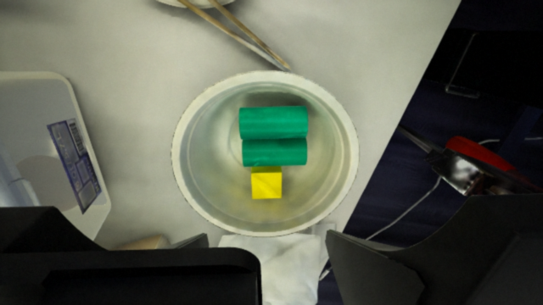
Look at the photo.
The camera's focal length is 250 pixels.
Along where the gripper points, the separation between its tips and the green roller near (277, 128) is 9.0 centimeters.
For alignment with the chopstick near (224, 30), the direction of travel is left.
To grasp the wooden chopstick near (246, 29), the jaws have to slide left.
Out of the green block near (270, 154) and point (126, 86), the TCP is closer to the green block near (270, 154).
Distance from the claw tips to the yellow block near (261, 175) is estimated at 8.5 centimeters.
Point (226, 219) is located 8.7 centimeters from the end effector's fingertips.
